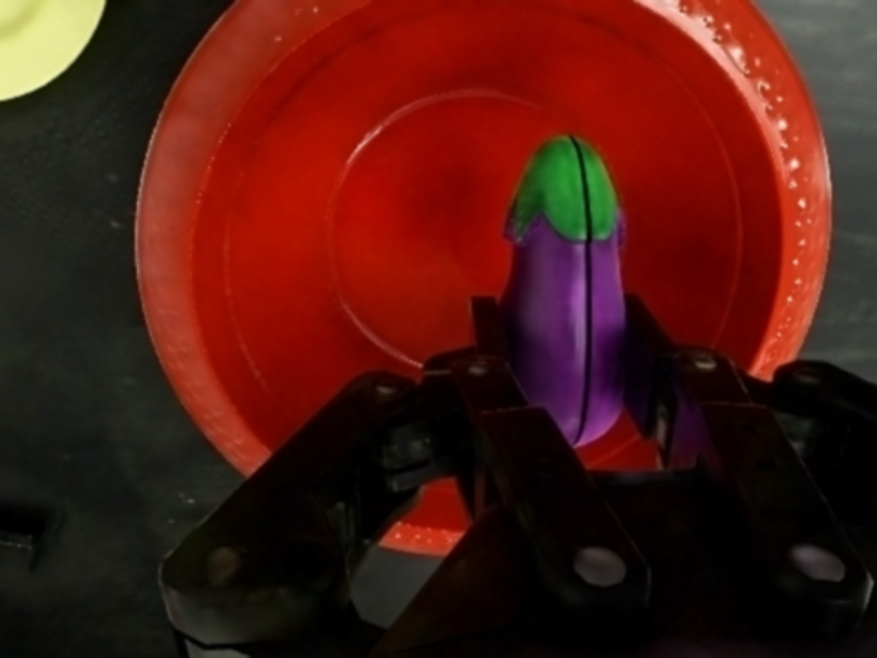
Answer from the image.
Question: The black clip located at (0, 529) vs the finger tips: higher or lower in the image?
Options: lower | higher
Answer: lower

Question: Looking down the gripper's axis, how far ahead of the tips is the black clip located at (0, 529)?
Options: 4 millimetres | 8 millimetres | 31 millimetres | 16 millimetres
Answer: 31 millimetres

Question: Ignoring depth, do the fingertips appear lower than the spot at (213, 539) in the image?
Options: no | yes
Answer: no

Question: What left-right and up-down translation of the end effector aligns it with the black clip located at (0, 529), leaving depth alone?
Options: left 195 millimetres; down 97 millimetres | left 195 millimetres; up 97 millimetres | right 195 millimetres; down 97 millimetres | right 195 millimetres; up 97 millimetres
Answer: left 195 millimetres; down 97 millimetres

